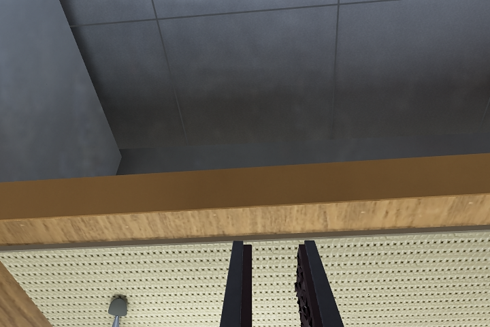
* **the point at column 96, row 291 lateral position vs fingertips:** 11 centimetres left
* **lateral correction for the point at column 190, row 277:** 5 centimetres left
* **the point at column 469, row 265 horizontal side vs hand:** Right
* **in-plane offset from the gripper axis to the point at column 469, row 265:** 13 centimetres right, 7 centimetres down
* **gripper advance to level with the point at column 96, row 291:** 11 centimetres
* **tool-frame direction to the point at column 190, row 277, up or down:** Down
